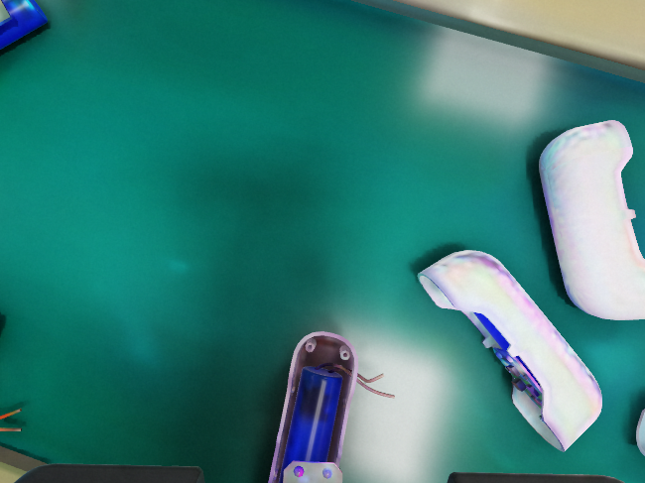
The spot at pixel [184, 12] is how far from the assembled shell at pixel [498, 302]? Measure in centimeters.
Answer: 21.9 cm
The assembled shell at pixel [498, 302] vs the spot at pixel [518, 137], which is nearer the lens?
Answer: the assembled shell at pixel [498, 302]
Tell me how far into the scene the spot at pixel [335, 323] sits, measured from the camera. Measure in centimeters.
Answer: 19.7 cm
